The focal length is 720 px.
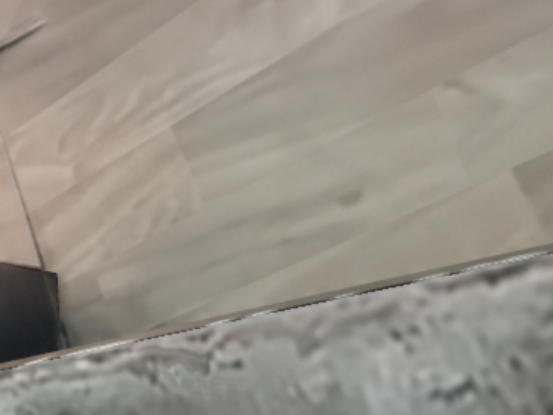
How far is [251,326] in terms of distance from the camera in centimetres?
15.5

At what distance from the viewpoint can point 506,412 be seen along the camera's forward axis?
12.4 centimetres

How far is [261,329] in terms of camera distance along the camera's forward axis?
0.154 meters

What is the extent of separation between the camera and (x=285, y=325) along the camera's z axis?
15.0cm

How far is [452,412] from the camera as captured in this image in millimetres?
130

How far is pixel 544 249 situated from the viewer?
0.120 meters

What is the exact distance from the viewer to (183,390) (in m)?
0.169

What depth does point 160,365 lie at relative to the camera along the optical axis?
172 millimetres
